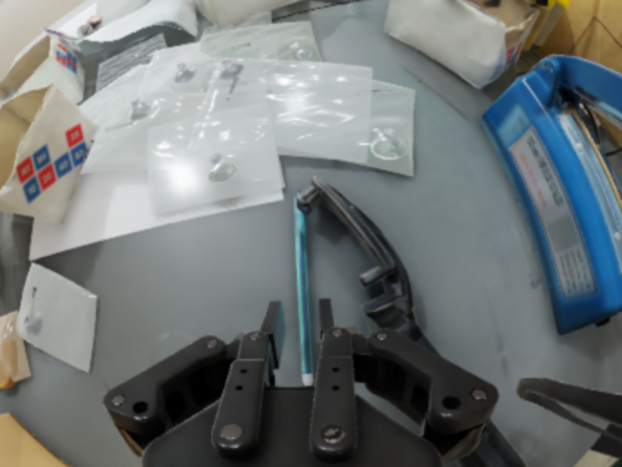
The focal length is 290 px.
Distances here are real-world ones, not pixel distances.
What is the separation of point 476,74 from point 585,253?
21.0 cm

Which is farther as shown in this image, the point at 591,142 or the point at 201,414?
the point at 591,142

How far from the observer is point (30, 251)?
0.221m

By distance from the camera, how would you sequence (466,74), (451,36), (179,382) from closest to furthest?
1. (179,382)
2. (451,36)
3. (466,74)

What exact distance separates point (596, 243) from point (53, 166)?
0.460m

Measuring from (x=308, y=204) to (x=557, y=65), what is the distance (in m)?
0.224

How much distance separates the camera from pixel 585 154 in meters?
0.144

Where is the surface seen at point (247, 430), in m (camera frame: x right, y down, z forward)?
(-0.016, 0.050, 0.061)

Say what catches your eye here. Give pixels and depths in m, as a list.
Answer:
- white paper sheet [169, 6]: 0.310 m
- blue heat sealer [562, 157]: 0.155 m
- teal pen [300, 225]: 0.209 m
- clear bag [392, 108]: 0.240 m

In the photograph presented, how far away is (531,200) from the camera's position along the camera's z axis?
0.197m

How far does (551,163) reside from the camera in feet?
0.545

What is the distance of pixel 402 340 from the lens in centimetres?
10.5

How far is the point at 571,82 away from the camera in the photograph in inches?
5.26

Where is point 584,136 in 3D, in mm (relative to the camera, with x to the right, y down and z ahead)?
(207, -76, 143)

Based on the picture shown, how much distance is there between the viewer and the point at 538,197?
188mm

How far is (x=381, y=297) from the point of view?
7.10 inches

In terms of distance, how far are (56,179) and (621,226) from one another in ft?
1.587
